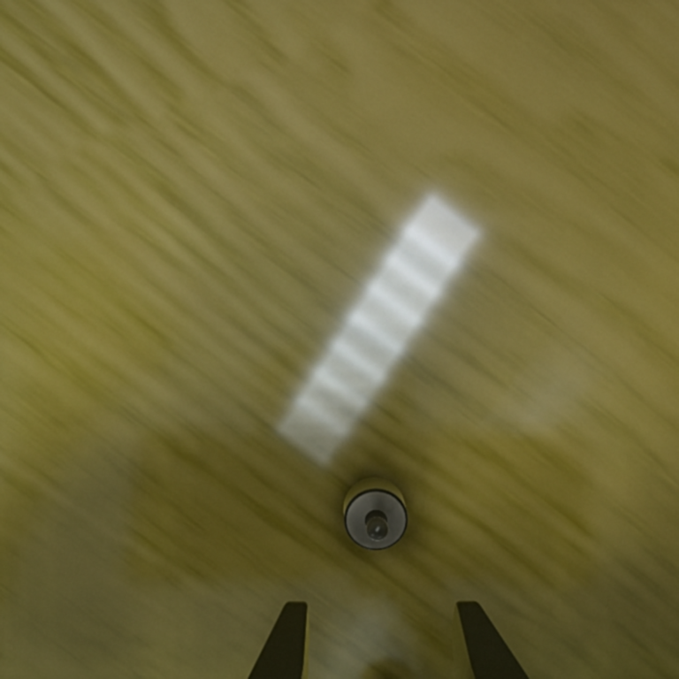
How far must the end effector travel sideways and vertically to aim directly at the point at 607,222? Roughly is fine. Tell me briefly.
Shift 5 cm right and 5 cm up.
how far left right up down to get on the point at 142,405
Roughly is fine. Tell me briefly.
Needs 5 cm left and 1 cm up to point at the point at 142,405.
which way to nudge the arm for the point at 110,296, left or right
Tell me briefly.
Left, as far as I can tell.
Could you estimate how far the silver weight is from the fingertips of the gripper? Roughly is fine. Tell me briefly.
Something like 2 cm.
